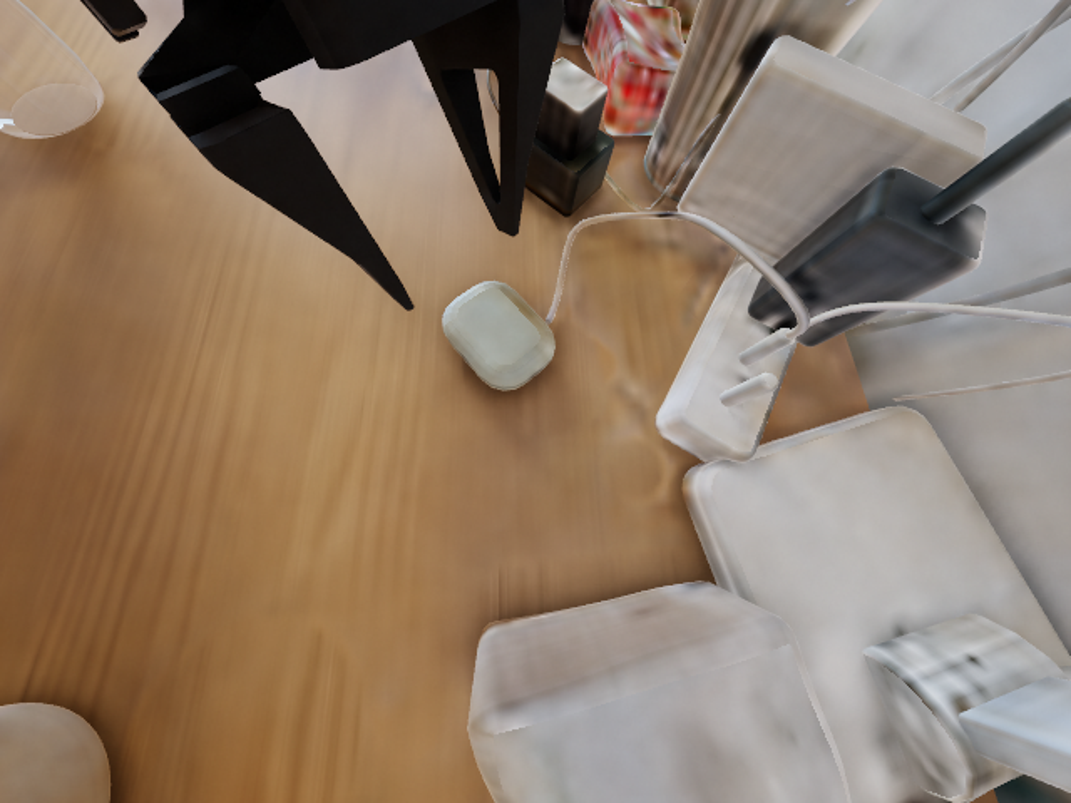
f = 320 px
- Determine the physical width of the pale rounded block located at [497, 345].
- My estimate is 5.5 cm.
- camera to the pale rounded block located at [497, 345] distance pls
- Roughly 15.7 cm.
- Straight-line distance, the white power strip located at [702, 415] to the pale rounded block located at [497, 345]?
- Roughly 10.2 cm in a straight line.
